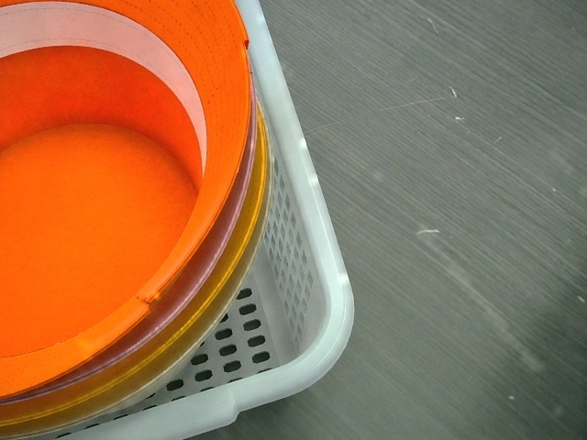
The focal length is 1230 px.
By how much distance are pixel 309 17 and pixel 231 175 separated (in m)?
0.277

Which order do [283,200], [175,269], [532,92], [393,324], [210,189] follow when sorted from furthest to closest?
1. [532,92]
2. [393,324]
3. [283,200]
4. [210,189]
5. [175,269]

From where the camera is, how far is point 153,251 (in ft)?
2.018

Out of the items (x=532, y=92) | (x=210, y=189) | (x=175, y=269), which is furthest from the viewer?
(x=532, y=92)

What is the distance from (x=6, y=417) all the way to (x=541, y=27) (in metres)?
0.385

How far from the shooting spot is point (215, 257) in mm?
491

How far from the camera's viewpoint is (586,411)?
0.607 metres

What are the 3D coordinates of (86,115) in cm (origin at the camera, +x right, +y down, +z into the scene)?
(-10.9, -5.5, 64.8)

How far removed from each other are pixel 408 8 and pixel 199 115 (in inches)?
8.58

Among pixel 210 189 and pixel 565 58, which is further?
pixel 565 58

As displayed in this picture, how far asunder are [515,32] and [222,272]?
0.931ft

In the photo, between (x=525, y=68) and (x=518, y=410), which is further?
(x=525, y=68)

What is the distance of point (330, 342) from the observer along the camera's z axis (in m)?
0.530

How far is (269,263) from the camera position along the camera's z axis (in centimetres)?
65.8

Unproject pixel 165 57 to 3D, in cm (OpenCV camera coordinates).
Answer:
(-6.0, -7.6, 57.6)

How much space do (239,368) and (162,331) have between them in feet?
0.374

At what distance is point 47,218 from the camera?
63.4 centimetres

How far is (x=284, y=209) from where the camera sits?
594 mm

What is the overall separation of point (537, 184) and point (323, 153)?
0.393ft

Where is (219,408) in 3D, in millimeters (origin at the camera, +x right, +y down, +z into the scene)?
(-31, 80, 524)

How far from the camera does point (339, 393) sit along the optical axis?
0.631 metres

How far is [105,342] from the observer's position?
0.465m

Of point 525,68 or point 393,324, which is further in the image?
point 525,68
